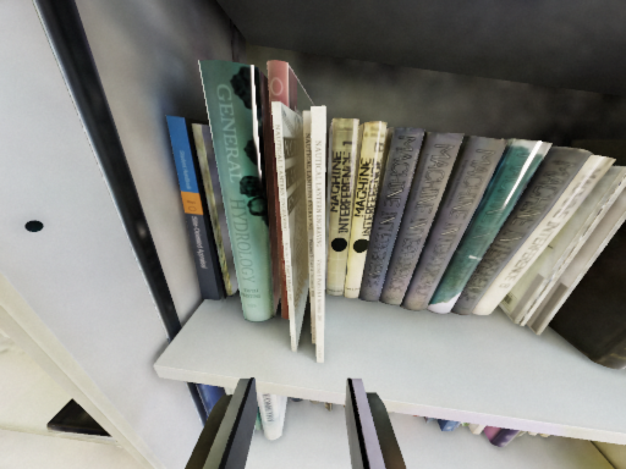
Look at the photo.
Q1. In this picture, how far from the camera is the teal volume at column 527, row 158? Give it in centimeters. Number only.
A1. 19.5

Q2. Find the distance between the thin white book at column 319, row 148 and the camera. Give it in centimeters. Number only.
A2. 11.0

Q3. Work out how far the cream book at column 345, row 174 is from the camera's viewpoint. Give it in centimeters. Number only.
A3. 21.9

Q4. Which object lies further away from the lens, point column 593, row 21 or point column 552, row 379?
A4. point column 552, row 379

